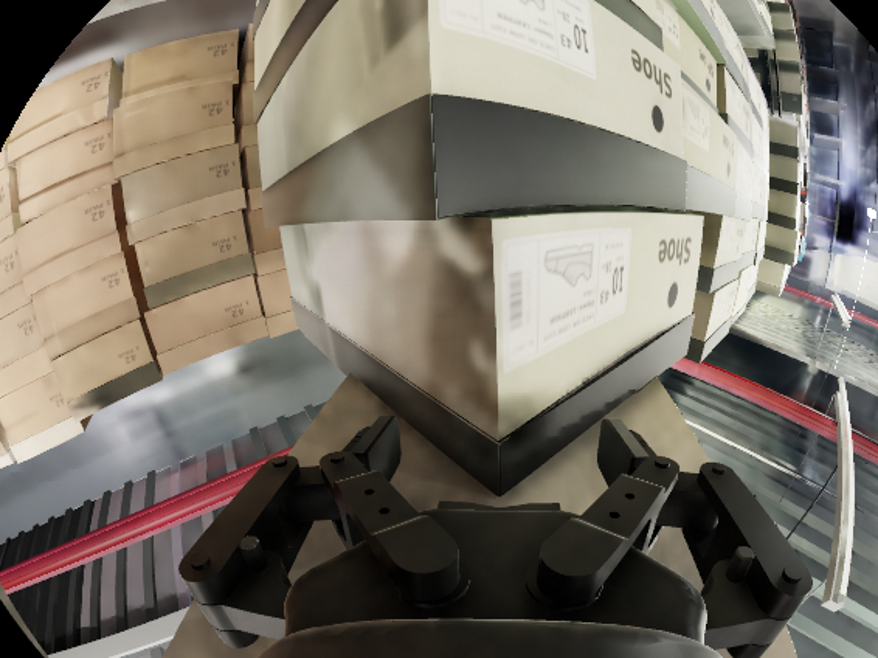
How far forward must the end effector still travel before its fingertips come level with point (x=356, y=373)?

88 millimeters

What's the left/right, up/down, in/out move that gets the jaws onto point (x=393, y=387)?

59 millimeters to the left, 7 millimeters up, 43 millimeters forward

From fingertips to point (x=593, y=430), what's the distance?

64 millimeters

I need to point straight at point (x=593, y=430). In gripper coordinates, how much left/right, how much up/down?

52 millimeters to the right, 13 millimeters down

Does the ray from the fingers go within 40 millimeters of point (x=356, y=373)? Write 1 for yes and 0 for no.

0

